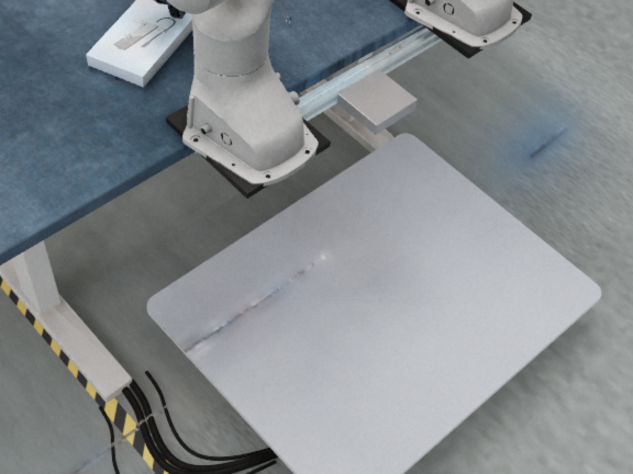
* **range pixel column 11, row 128 to pixel column 213, row 79 (feet):** 1
* **farther from camera (pixel column 88, row 374 vs pixel column 213, row 79):** pixel column 88, row 374
* **pixel column 44, row 68 camera distance (feet):** 5
* **pixel column 137, row 4 depth estimate (feet):** 5
* **range to pixel column 11, row 128 (feet):** 5
* **pixel column 79, row 71 depth estimate (feet):** 5
* **straight-line distance pixel column 137, row 4 to pixel column 88, row 374 (feet):** 3
